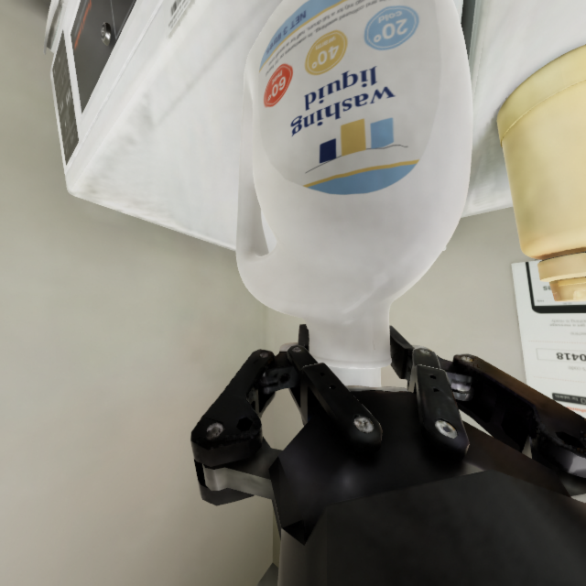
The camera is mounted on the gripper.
<question>The white laundry detergent bottle at <369, 119> and the point at <5, 103>: which one is nearer to the camera?</question>
<answer>the white laundry detergent bottle at <369, 119></answer>
<question>The point at <504, 339> is less than 30 centimeters from camera, true? (Y/N)</question>
<answer>N</answer>
<question>Depth estimate for the point at <341, 438>, please. A rough figure will do.</question>
<answer>7 centimeters</answer>
<question>Pick the nearer of the point at <100, 23> and the point at <469, 109>.</question>
<answer>the point at <469, 109></answer>
<question>How much distance lies between the point at <100, 23> and the white laundry detergent bottle at <369, 119>, point to point? A rough figure will do.</question>
<answer>43 centimeters</answer>
<question>Distance from the point at <341, 438> to the point at <462, 188>? A rough figure will do.</question>
<answer>13 centimeters</answer>
<question>Find the distance between the point at <462, 188> and the camera. A rough figure will do.</question>
<answer>11 centimeters</answer>
<question>What's the z-distance of the point at <318, 320> from the camera? A rough figure will do.</question>
<answer>13 centimeters</answer>
